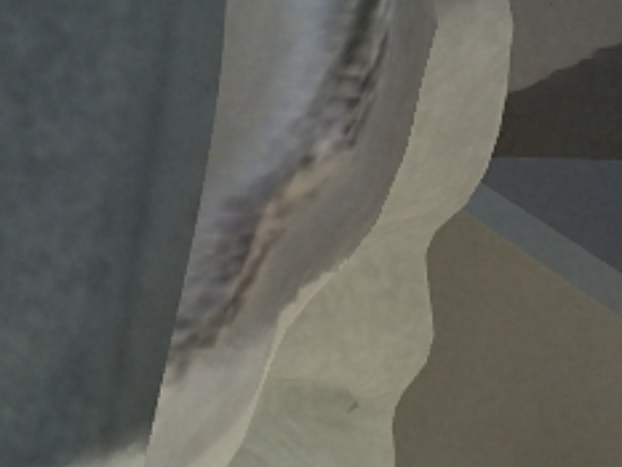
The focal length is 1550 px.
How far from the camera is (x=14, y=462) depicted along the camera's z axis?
0.17 meters

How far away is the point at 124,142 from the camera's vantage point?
159 mm

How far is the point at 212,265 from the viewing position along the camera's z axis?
7.16 inches

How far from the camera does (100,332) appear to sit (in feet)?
0.54

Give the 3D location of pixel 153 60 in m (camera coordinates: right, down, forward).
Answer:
(-0.016, -0.018, 0.157)

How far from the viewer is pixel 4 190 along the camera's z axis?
0.16 m

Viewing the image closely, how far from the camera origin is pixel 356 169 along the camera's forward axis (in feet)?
0.63

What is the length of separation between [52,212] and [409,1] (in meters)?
0.06

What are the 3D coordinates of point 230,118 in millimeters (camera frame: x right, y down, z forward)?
(-9, -14, 183)

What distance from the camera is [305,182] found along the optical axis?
18.7 cm

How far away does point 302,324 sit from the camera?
0.27m

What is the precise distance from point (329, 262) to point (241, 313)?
1.6cm

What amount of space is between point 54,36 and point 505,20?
0.13m

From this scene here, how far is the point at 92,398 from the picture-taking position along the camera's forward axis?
16.7 centimetres

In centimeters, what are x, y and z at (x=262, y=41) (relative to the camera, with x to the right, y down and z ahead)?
(-0.6, -2.3, 18.2)
